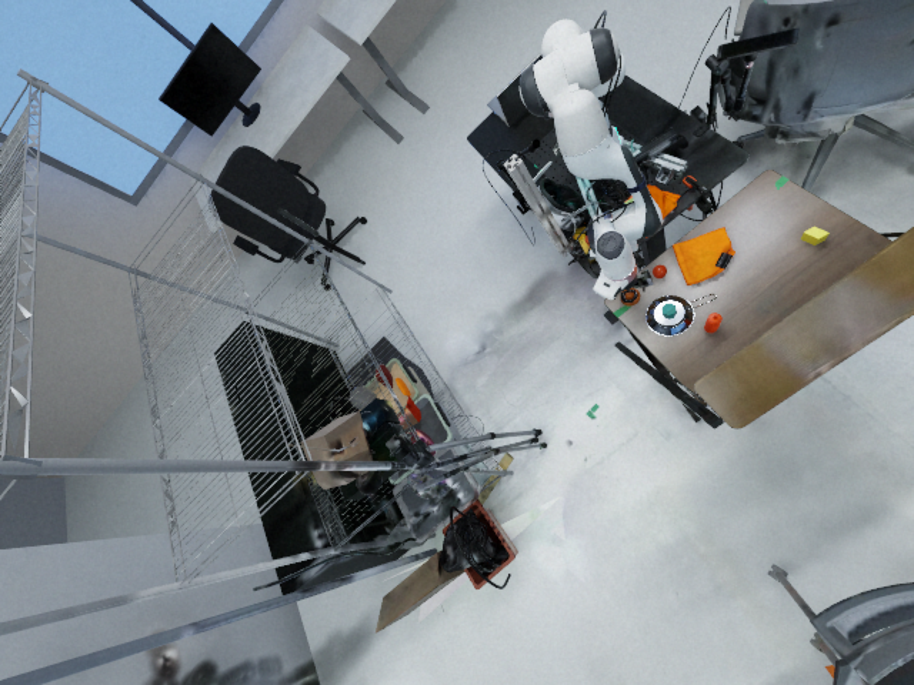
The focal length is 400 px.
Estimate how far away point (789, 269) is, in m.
1.146
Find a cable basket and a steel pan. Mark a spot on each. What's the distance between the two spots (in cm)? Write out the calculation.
Cable basket: at (480, 530), depth ≈ 182.3 cm
Steel pan: at (654, 324), depth ≈ 126.5 cm
Gap in the image plane ≈ 104.4 cm
Depth gap = 182.3 - 126.5 = 55.8 cm
Total distance = sqrt(gap in the image plane^2 + depth gap^2) = sqrt(104.4^2 + 55.8^2) = 118.4 cm
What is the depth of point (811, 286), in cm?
111.0
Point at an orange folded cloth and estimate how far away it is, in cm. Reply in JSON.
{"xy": [709, 253], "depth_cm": 124.1}
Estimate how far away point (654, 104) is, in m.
1.475
